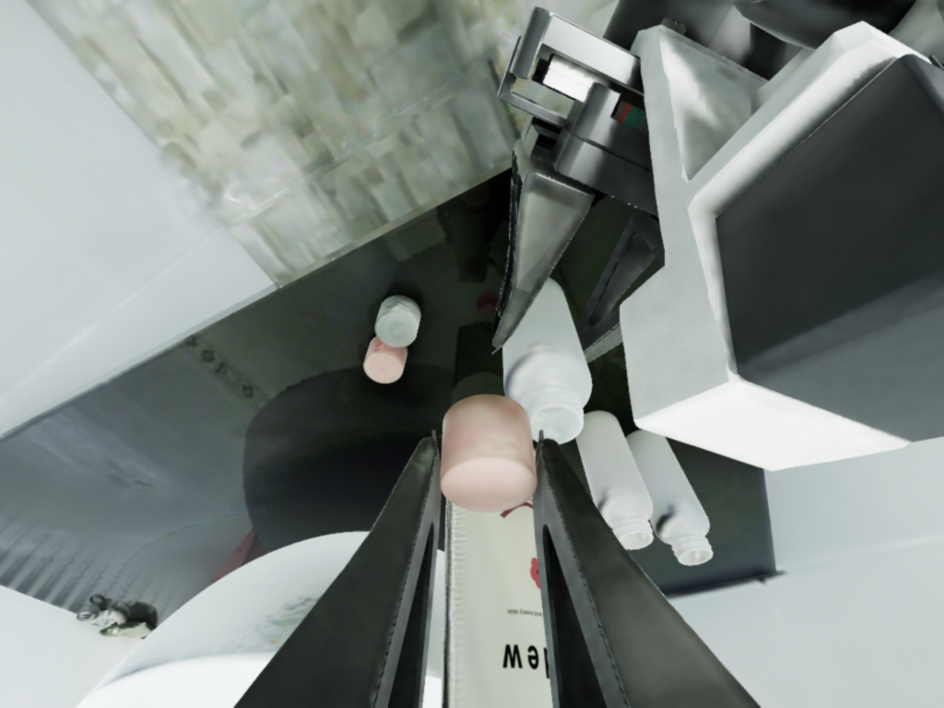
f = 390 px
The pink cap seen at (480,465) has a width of 2.2 cm.
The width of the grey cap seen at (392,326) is 2.3 cm.
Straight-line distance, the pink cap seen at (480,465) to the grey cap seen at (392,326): 14.1 cm.
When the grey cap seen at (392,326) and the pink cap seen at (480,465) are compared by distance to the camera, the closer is the pink cap.
